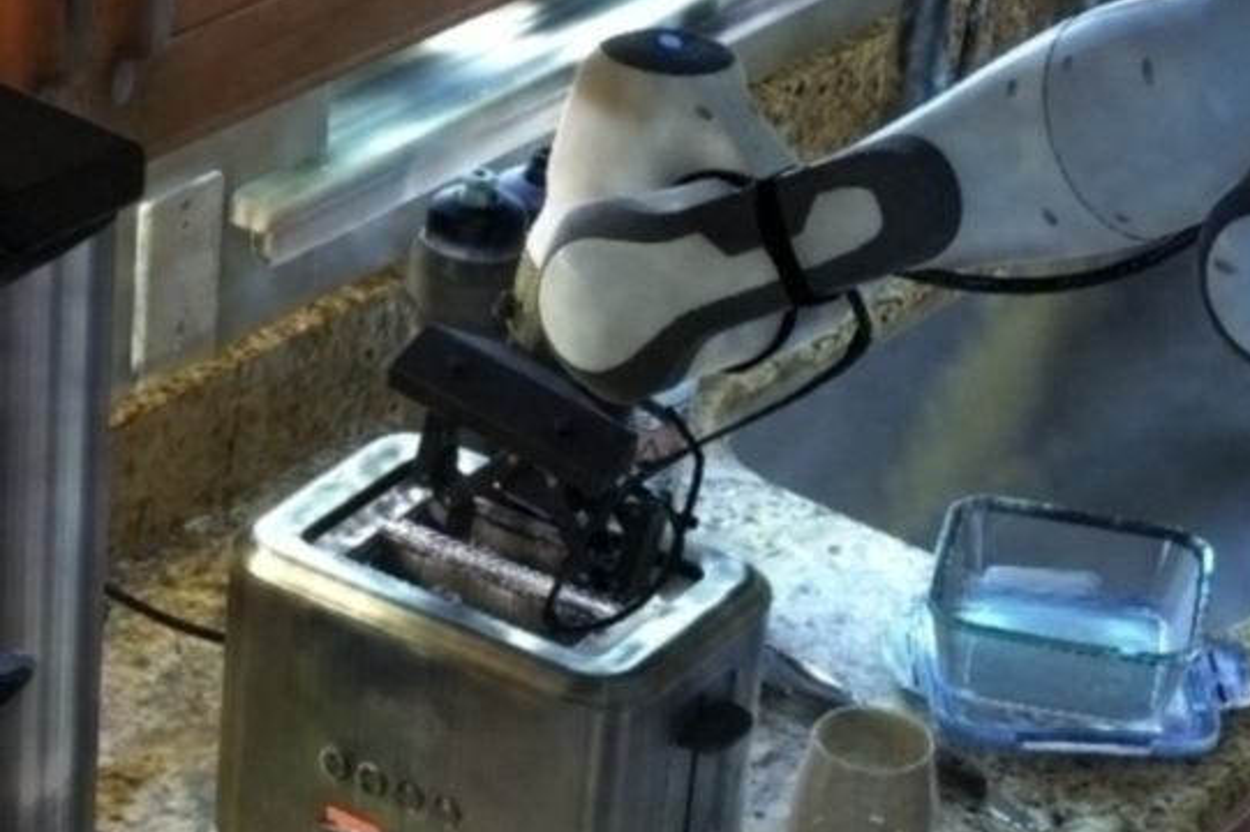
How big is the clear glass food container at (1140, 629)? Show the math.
Actual size ≈ 16.3 cm
Edge pixels: (929, 589), (1203, 635)
Apparent size = √((1203 − 929)² + (635 − 589)²) = 278 px
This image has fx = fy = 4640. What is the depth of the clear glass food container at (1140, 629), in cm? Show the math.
Depth = focal length × actual size / apparent size = 4640 × 16.3 / 278 = 272.1 cm
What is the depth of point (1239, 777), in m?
2.732
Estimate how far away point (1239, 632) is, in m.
2.877
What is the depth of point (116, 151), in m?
1.381
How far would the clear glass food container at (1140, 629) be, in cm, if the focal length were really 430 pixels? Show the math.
Depth = focal length × actual size / apparent size = 430 × 16.3 / 278 = 25.2 cm
